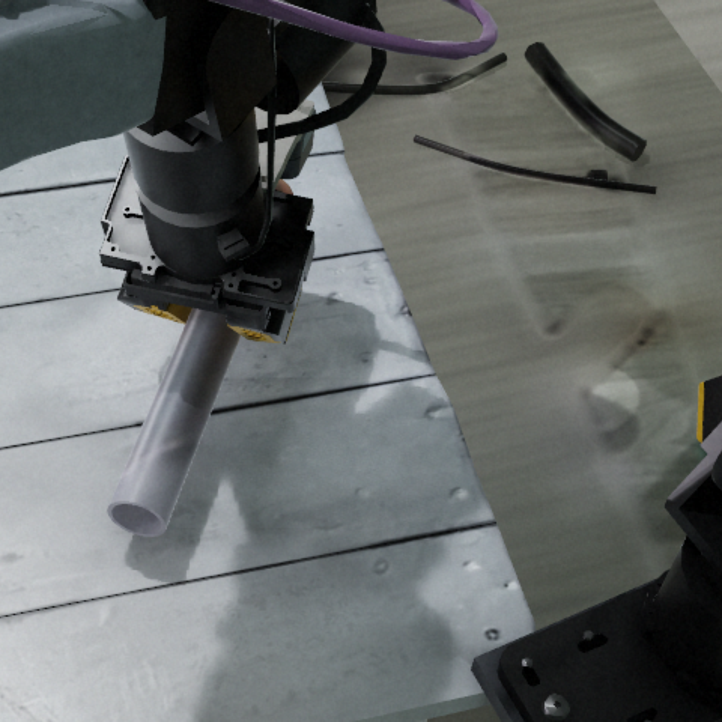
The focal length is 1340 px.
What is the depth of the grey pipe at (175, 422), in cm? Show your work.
Actual size ≈ 2.9 cm
Endpoints: (148, 412), (202, 433)
Size in the image = √((202 - 148)² + (433 - 412)²) = 58 px
Distance = focal length · actual size / size in the image = 1340 · 2.9 / 58 = 67.0 cm
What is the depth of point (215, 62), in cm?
48.9
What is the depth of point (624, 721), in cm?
59.2
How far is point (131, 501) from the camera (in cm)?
62.8
